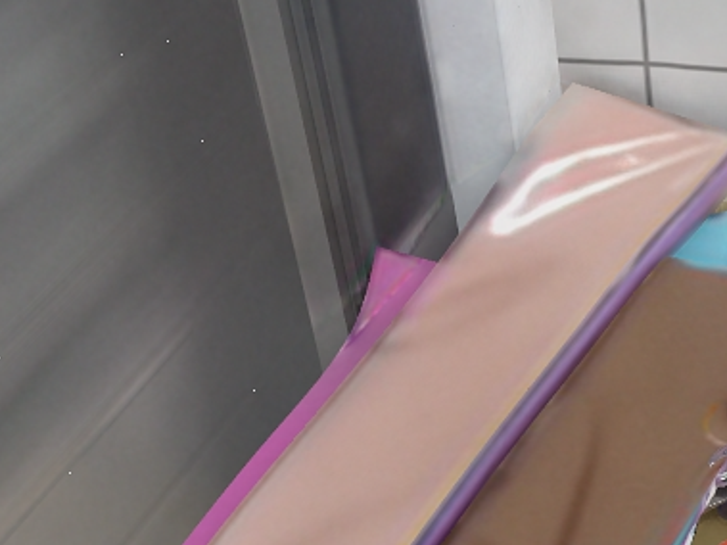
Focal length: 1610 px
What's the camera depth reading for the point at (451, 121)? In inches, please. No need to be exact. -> 35
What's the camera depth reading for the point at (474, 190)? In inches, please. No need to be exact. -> 36
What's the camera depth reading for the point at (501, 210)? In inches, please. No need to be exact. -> 33
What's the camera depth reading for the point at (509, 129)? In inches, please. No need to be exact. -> 34
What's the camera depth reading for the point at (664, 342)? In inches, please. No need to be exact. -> 29
